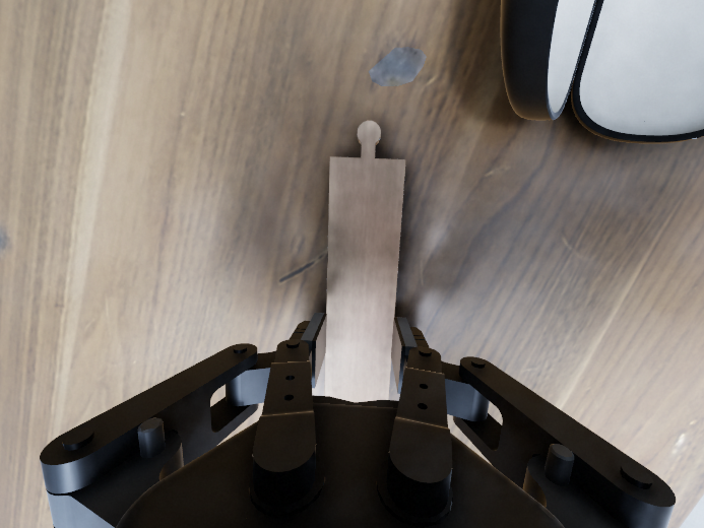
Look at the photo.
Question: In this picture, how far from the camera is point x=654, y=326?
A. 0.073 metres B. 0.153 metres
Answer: B

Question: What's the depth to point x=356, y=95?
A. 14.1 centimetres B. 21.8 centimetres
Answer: A

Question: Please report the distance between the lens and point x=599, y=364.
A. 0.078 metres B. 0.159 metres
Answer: B

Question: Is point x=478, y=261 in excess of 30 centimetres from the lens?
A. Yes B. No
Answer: B

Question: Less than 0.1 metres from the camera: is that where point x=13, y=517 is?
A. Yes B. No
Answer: B

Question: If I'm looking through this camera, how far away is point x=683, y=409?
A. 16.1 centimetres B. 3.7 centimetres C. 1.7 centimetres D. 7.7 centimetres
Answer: A

